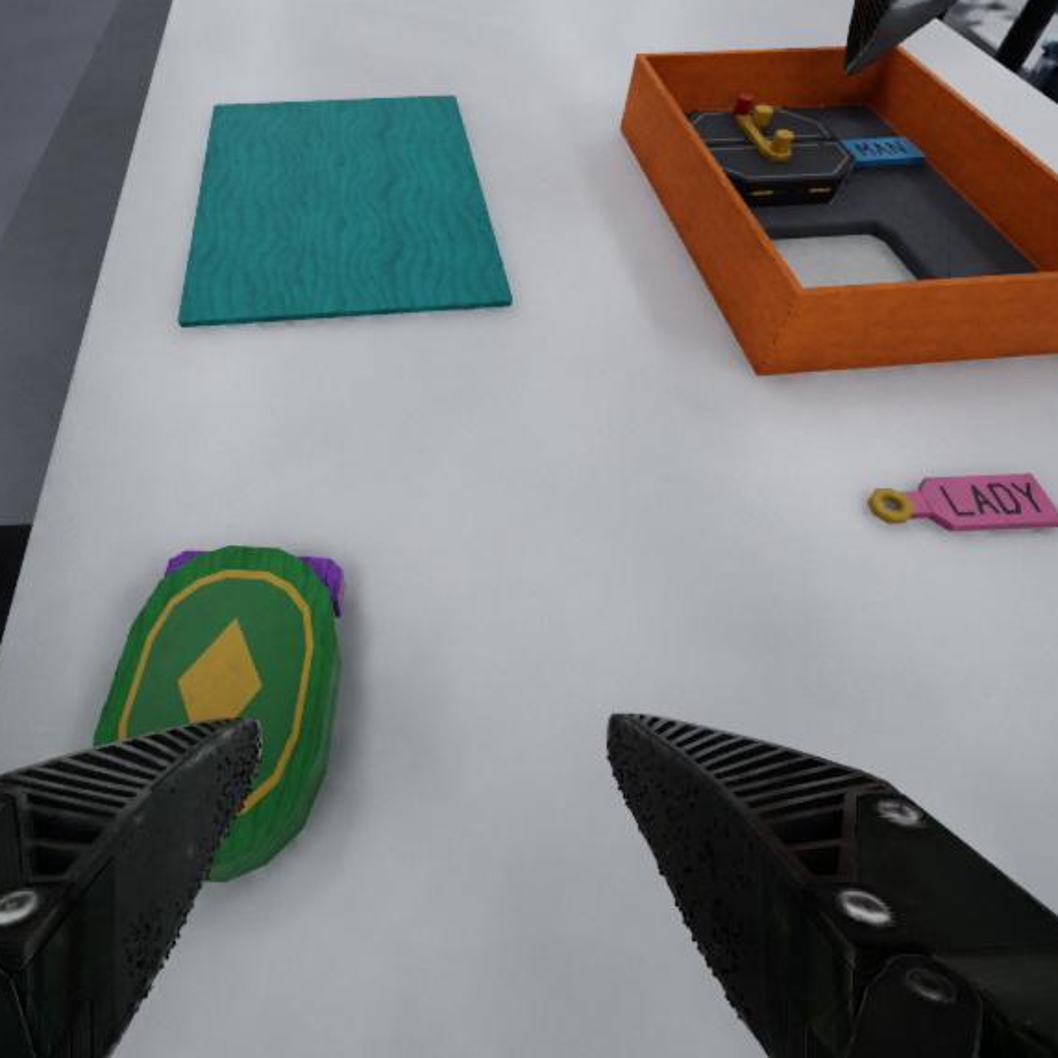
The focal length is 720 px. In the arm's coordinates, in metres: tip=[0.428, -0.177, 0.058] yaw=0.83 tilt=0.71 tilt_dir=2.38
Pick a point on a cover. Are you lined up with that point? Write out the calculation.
Cover: pixel (424, 230)
Going straight down, the gripper lands at: (431, 785)
Offset right in the picture ≈ -0.003 m
Offset up in the picture ≈ 0.266 m
Picture right, in the arm's axes = (cos(yaw), sin(yaw)) = (cos(0.83), sin(0.83)) = (0.675, 0.738)
Picture up, in the arm's axes = (-sin(yaw), cos(yaw)) = (-0.738, 0.675)
Move = offset right · picture right + offset up · picture up = -0.003 · (0.675, 0.738) + 0.266 · (-0.738, 0.675) = (-0.198, 0.177) m
Goal = tip + move = (0.428, -0.177) + (-0.198, 0.177) = (0.230, 0.000) m
Length of the move = √((-0.198)² + 0.177²) = 0.266 m
Lined up (within 0.02 m)? 0.266 ≥ 0.02, so no
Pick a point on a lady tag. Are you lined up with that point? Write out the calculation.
Lady tag: pixel (968, 504)
Going straight down, the gripper lands at: (431, 785)
Offset right in the picture ≈ 0.199 m
Offset up in the picture ≈ 0.095 m
Picture right, in the arm's axes = (cos(yaw), sin(yaw)) = (cos(0.83), sin(0.83)) = (0.675, 0.738)
Picture up, in the arm's axes = (-sin(yaw), cos(yaw)) = (-0.738, 0.675)
Move = offset right · picture right + offset up · picture up = 0.199 · (0.675, 0.738) + 0.095 · (-0.738, 0.675) = (0.064, 0.211) m
Goal = tip + move = (0.428, -0.177) + (0.064, 0.211) = (0.492, 0.034) m
Length of the move = √(0.064² + 0.211²) = 0.220 m
Lined up (within 0.02 m)? 0.220 ≥ 0.02, so no
